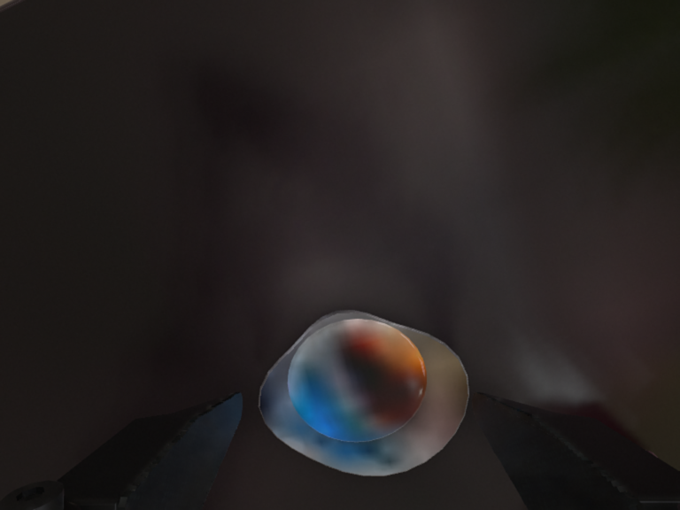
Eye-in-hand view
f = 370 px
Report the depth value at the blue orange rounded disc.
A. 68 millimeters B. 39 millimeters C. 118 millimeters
C
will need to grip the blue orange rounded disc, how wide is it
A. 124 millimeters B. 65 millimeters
B
